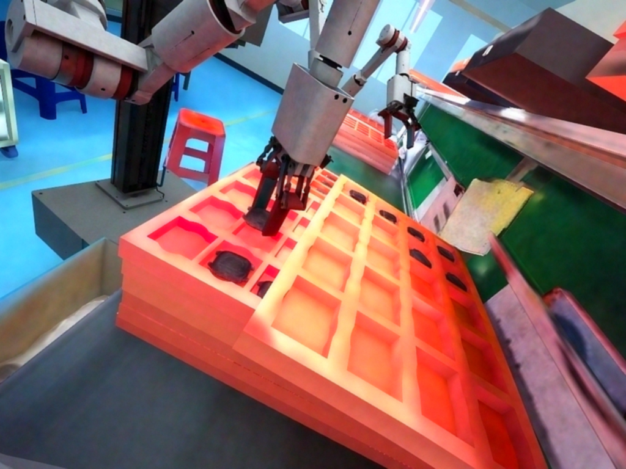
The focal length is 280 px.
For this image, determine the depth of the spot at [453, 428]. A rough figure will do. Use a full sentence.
Looking through the camera, the spot at [453, 428] is about 0.29 metres away.

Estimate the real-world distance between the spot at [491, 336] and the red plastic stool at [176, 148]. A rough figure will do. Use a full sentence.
The Euclidean distance from the spot at [491, 336] to the red plastic stool at [176, 148] measures 1.93 metres.

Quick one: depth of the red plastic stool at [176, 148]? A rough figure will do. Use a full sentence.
The photo places the red plastic stool at [176, 148] at a depth of 1.82 metres.

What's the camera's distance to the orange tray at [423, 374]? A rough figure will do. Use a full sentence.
The orange tray at [423, 374] has a depth from the camera of 0.33 metres.

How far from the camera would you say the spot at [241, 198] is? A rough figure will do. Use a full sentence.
The spot at [241, 198] lies at roughly 0.50 metres from the camera.

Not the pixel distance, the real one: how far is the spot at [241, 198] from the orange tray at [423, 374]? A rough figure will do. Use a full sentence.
The direct distance between the spot at [241, 198] and the orange tray at [423, 374] works out to 0.38 metres.

